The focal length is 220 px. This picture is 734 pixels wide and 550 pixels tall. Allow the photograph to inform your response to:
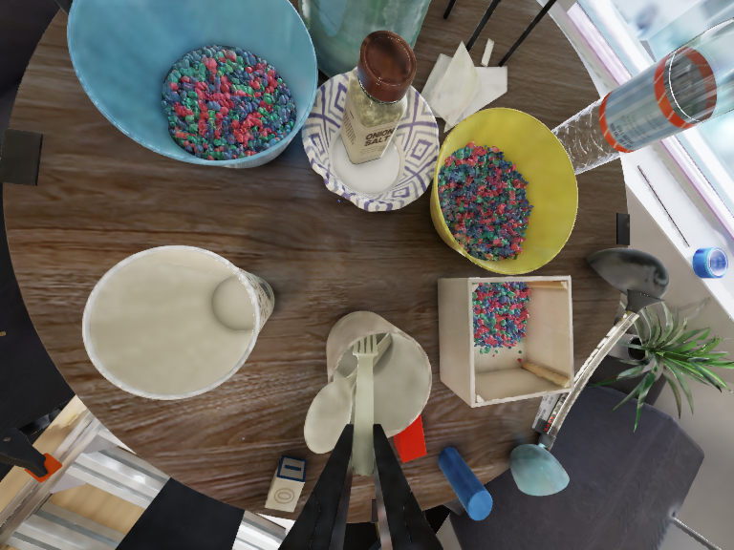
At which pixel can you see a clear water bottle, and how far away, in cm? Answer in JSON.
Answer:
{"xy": [638, 103], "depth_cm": 18.5}

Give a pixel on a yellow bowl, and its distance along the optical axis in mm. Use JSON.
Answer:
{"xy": [501, 229], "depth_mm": 268}

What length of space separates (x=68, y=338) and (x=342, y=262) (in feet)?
0.889

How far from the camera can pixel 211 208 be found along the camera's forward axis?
0.763ft

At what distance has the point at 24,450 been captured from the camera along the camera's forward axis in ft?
1.149

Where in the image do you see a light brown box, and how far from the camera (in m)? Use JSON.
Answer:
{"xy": [533, 349], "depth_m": 0.289}

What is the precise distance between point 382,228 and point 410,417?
197mm

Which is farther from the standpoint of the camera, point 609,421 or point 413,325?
point 609,421

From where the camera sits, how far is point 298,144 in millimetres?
251

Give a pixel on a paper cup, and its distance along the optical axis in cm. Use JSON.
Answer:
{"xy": [164, 348], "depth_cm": 15.6}

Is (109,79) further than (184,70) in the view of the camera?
No

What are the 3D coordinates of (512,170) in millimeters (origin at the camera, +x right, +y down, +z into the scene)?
(187, -134, 279)

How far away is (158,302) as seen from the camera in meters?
0.160

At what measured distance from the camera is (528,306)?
29.4 centimetres

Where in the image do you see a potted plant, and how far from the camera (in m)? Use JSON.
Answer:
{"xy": [674, 334], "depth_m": 0.754}

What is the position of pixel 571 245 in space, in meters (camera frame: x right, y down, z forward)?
(0.307, -0.044, 0.327)

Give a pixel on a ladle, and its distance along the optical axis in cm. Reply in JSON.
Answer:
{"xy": [622, 269], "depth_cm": 27.5}

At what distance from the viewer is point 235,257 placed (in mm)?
236

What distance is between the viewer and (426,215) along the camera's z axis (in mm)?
281

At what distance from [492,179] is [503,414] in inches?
12.38

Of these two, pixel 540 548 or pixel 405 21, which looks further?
pixel 540 548

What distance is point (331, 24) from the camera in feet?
0.659

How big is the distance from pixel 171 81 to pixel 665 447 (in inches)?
61.70
